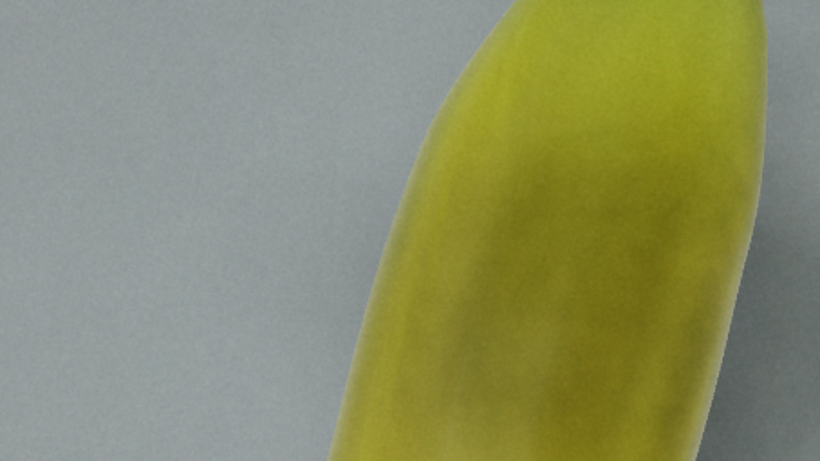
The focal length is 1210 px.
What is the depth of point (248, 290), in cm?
20.5
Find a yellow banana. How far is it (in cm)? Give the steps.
Location: (584, 357)
Opposite edges: (366, 305), (718, 376)
Span in the image = √((718 - 366)² + (376 - 305)²) = 359 px
Real span ≈ 3.1 cm
Distance = focal length × real span / span in the image = 1210 × 3.1 / 359 = 10.4 cm
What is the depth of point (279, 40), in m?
0.21
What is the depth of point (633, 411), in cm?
9.8
